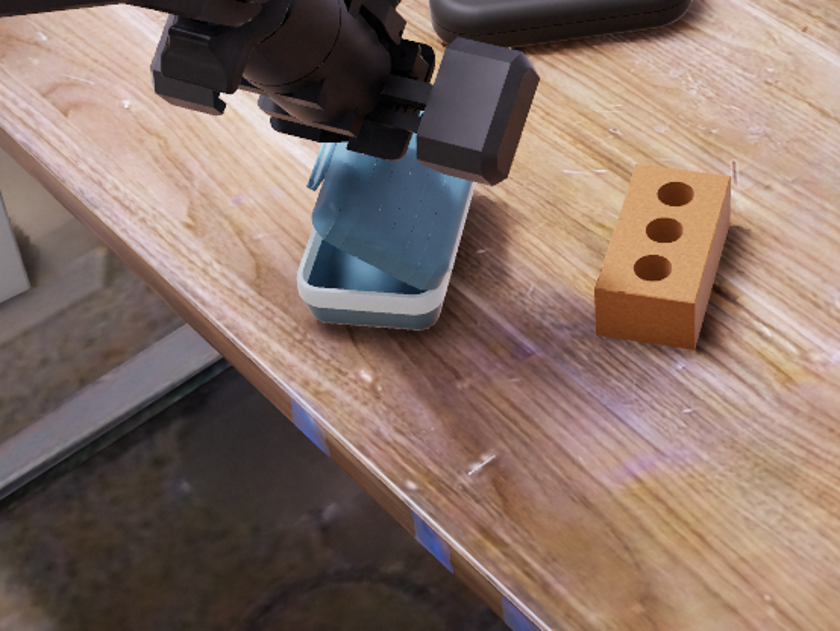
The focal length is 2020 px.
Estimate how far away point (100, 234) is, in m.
1.14
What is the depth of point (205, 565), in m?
2.04
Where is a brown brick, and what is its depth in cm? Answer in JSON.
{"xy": [660, 205], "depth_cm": 106.4}
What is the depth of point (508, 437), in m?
1.00
